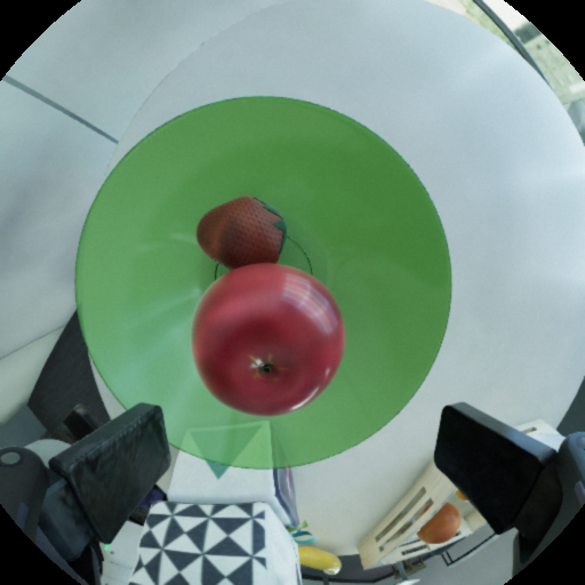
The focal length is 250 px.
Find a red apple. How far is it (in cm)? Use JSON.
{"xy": [281, 338], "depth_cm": 8.8}
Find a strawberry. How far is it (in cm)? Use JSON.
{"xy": [264, 233], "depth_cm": 11.7}
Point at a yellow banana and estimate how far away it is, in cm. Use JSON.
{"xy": [327, 561], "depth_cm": 21.9}
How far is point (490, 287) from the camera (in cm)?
18.4
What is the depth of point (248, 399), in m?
0.095
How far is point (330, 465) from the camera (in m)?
0.203
